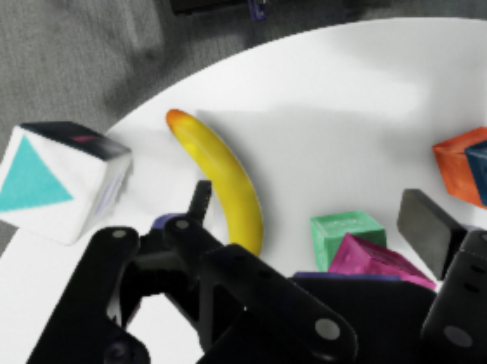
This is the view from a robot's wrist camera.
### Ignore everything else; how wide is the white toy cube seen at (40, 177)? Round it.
10 centimeters wide.

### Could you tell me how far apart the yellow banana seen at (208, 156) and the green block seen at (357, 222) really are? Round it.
Around 15 centimeters.

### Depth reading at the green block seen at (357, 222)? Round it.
I'd say 32 centimeters.

